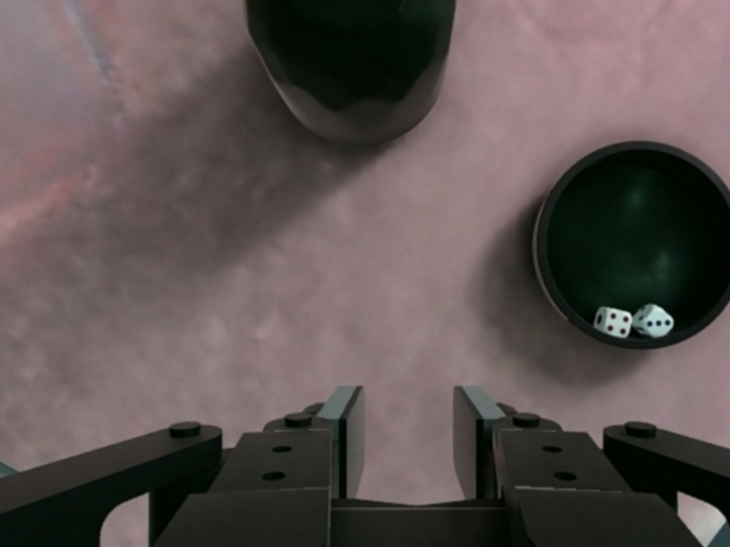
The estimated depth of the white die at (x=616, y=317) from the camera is 19.8 centimetres.
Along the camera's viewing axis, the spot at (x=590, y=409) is 21.2 centimetres out.
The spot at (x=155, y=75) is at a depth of 22.7 centimetres.
